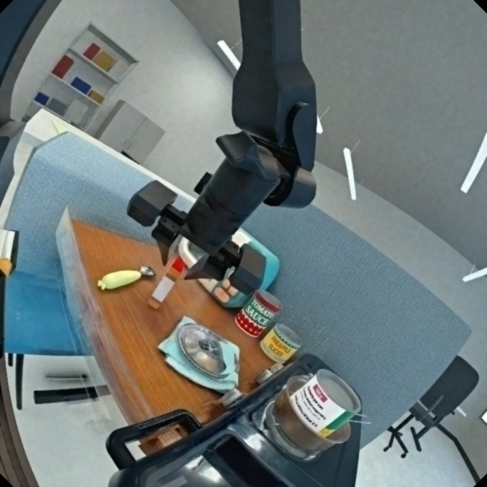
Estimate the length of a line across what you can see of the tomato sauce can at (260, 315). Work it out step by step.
True size ≈ 6.3 cm
Edge pixels: (246, 303), (269, 323)
Apparent size = sqrt((269 - 246)^2 + (323 - 303)^2) = 30 px
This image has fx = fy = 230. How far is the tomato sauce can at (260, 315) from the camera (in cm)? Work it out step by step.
Distance from the camera = focal length * true size / apparent size = 230 * 6.3 / 30 = 48.3 cm
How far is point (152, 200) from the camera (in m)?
0.244
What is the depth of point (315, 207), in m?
0.555
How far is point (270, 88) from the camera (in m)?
0.151
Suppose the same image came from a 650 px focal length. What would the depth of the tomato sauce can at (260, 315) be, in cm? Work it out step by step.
Distance from the camera = focal length * true size / apparent size = 650 * 6.3 / 30 = 136.5 cm
